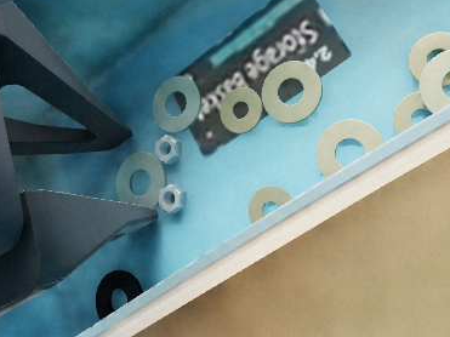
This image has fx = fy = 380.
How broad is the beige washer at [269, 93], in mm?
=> 22
